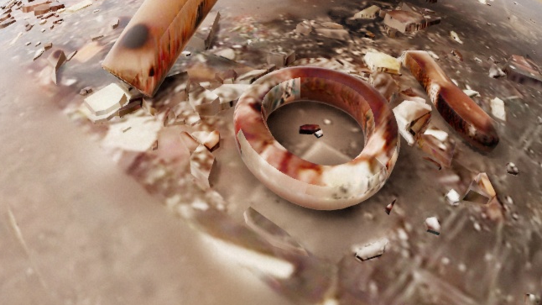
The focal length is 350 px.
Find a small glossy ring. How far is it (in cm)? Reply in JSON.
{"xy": [341, 86], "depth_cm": 8.4}
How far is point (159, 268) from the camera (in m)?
0.06
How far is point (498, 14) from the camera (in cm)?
16.0
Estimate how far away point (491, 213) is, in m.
0.07
